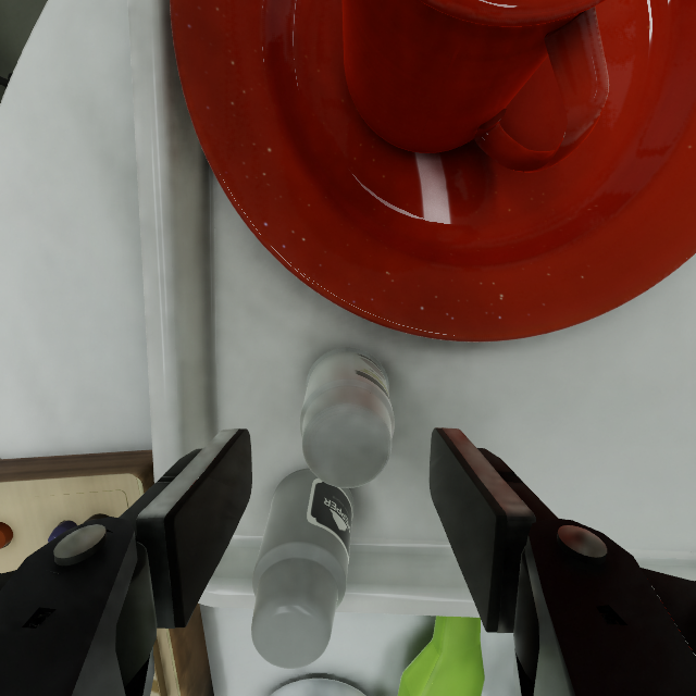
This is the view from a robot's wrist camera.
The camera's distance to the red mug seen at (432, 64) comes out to 0.09 meters.
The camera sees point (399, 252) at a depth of 0.14 meters.
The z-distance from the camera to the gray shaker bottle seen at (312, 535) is 0.13 meters.
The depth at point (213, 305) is 0.16 meters.
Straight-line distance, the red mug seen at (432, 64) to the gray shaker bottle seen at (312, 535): 0.17 meters.
